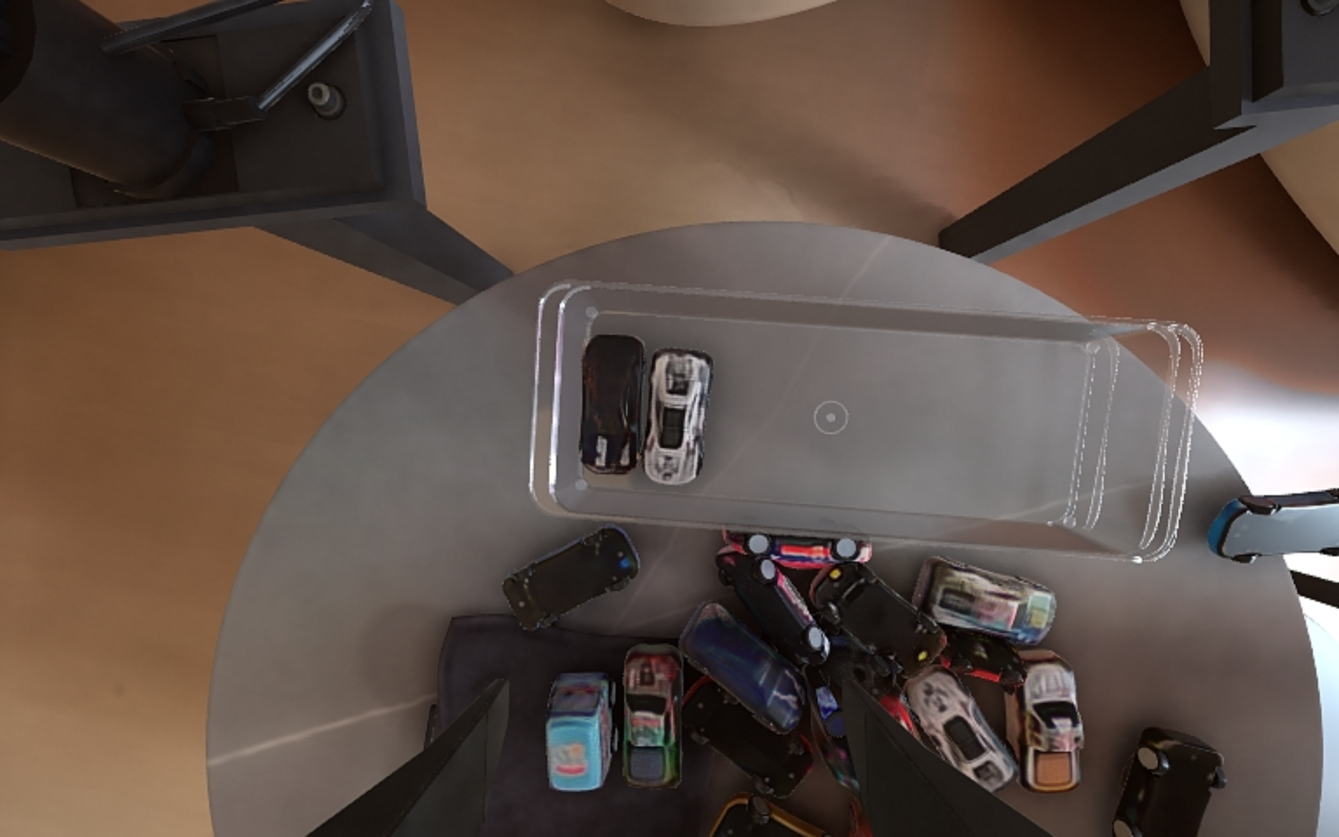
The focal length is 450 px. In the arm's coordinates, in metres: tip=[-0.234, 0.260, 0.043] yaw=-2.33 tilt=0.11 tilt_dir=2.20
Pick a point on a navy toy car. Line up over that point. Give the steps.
Navy toy car: at (738, 653)
Where the gripper would land: (677, 562)
Gap right in the picture ≈ 0.028 m
Gap up in the picture ≈ -0.033 m
Picture right, in the arm's axes = (cos(yaw), sin(yaw)) = (cos(-2.33), sin(-2.33)) = (-0.688, -0.725)
Picture up, in the arm's axes = (-sin(yaw), cos(yaw)) = (0.725, -0.688)
Move = gap right × picture right + gap up × picture up = 0.028 × (-0.688, -0.725) + (-0.033) × (0.725, -0.688) = (-0.043, 0.002) m
Target = tip + move = (-0.234, 0.260) + (-0.043, 0.002) = (-0.277, 0.262) m
Distance to move = √((-0.043)² + 0.002²) = 0.043 m
Lined up before moving (within 0.02 m)? 0.043 ≥ 0.02, so no
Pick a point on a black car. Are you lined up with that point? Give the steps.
Black car: at (600, 449)
Where the gripper would land: (677, 562)
Gap right in the picture ≈ -0.037 m
Gap up in the picture ≈ 0.061 m
Picture right, in the arm's axes = (cos(yaw), sin(yaw)) = (cos(-2.33), sin(-2.33)) = (-0.688, -0.725)
Picture up, in the arm's axes = (-sin(yaw), cos(yaw)) = (0.725, -0.688)
Move = gap right × picture right + gap up × picture up = -0.037 × (-0.688, -0.725) + 0.061 × (0.725, -0.688) = (0.070, -0.015) m
Target = tip + move = (-0.234, 0.260) + (0.070, -0.015) = (-0.164, 0.245) m
Distance to move = √(0.070² + (-0.015)²) = 0.072 m
Lined up (within 0.02 m)? 0.072 ≥ 0.02, so no
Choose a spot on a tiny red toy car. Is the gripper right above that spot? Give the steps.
Tiny red toy car: at (963, 649)
Where the gripper would land: (677, 562)
Gap right in the picture ≈ 0.139 m
Gap up in the picture ≈ -0.036 m
Picture right, in the arm's axes = (cos(yaw), sin(yaw)) = (cos(-2.33), sin(-2.33)) = (-0.688, -0.725)
Picture up, in the arm's axes = (-sin(yaw), cos(yaw)) = (0.725, -0.688)
Move = gap right × picture right + gap up × picture up = 0.139 × (-0.688, -0.725) + (-0.036) × (0.725, -0.688) = (-0.122, -0.076) m
Target = tip + move = (-0.234, 0.260) + (-0.122, -0.076) = (-0.356, 0.184) m
Distance to move = √((-0.122)² + (-0.076)²) = 0.144 m
Lined up (within 0.02 m)? 0.144 ≥ 0.02, so no
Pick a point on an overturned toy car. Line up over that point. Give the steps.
Overturned toy car: at (891, 639)
Where the gripper would land: (677, 562)
Gap right in the picture ≈ 0.102 m
Gap up in the picture ≈ -0.030 m
Picture right, in the arm's axes = (cos(yaw), sin(yaw)) = (cos(-2.33), sin(-2.33)) = (-0.688, -0.725)
Picture up, in the arm's axes = (-sin(yaw), cos(yaw)) = (0.725, -0.688)
Move = gap right × picture right + gap up × picture up = 0.102 × (-0.688, -0.725) + (-0.030) × (0.725, -0.688) = (-0.092, -0.053) m
Target = tip + move = (-0.234, 0.260) + (-0.092, -0.053) = (-0.326, 0.207) m
Distance to move = √((-0.092)² + (-0.053)²) = 0.106 m
Lined up before moving (within 0.02 m)? 0.106 ≥ 0.02, so no
